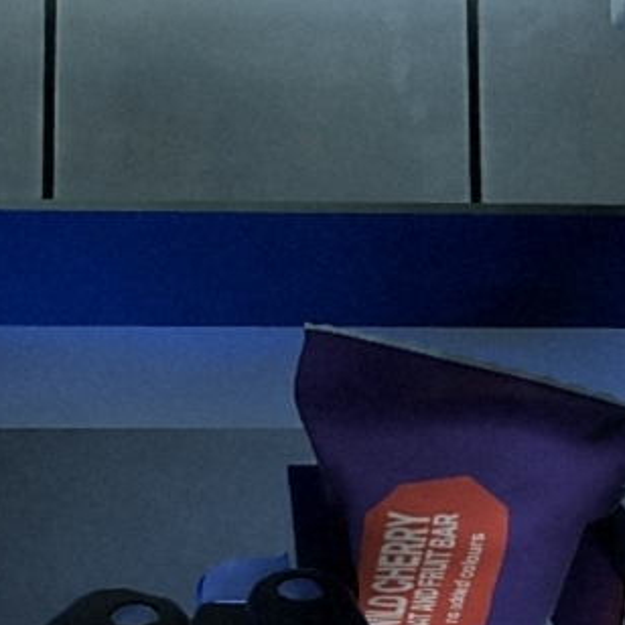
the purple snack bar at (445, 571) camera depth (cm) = 15.2
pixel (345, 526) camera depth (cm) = 14.4
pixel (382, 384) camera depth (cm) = 13.2
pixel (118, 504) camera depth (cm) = 49.1
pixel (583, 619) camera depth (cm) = 14.8
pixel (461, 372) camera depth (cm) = 12.6
